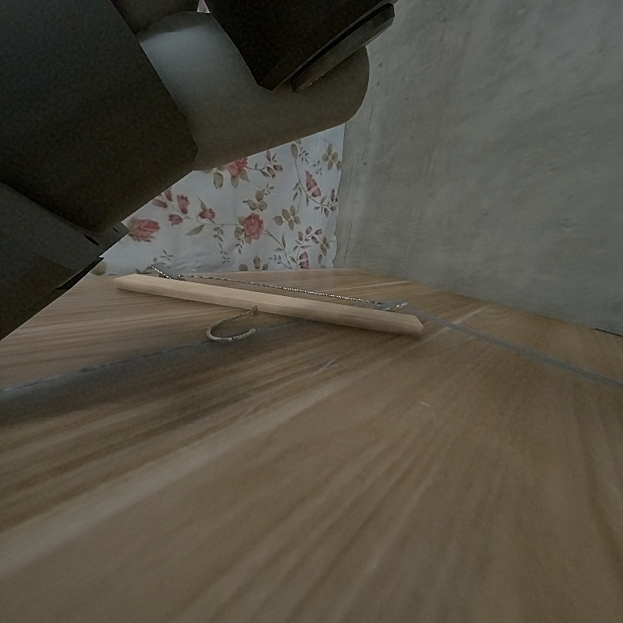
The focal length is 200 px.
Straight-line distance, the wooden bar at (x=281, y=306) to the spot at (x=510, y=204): 45 cm.
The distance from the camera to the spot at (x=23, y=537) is 6 cm.
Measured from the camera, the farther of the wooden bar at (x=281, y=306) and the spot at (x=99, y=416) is the wooden bar at (x=281, y=306).
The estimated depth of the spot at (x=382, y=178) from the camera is 54 cm.
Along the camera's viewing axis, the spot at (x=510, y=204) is 36 cm out.
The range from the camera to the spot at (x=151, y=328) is 18 cm.
